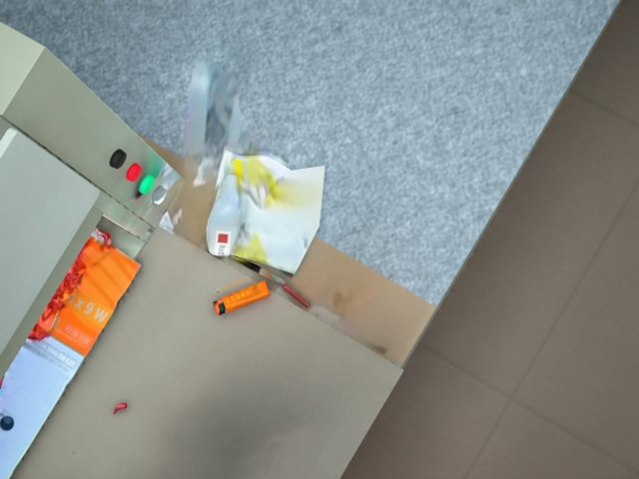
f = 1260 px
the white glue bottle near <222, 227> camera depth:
183cm
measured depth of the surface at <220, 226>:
183cm
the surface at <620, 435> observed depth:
241cm
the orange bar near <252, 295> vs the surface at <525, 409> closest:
the orange bar near <252, 295>
